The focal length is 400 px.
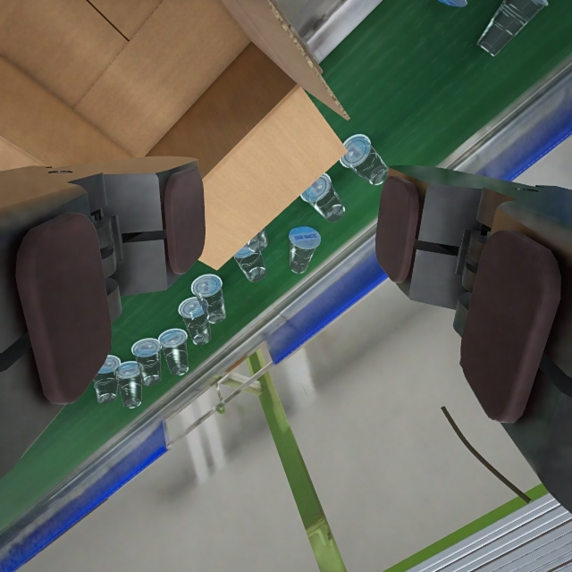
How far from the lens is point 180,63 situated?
48.4 cm

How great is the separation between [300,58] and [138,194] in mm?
225

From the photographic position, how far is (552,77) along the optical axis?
2.428 ft

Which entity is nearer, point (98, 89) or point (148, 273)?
point (148, 273)

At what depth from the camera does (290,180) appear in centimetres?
45.0

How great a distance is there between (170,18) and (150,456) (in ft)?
3.064

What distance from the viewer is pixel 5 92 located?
1.254 feet

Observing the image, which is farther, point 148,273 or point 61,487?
point 61,487

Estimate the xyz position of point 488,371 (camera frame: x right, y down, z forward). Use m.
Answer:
(0.034, 0.014, 0.068)

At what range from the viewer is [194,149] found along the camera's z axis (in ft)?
1.490

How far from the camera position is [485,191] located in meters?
0.090

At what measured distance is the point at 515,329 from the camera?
60 millimetres

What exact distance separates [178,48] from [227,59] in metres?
0.059

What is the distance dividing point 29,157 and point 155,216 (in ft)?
1.030

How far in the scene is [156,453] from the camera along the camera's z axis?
994 mm

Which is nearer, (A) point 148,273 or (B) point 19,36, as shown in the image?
(A) point 148,273

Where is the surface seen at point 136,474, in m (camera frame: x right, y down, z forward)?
(-0.376, 0.473, 1.011)
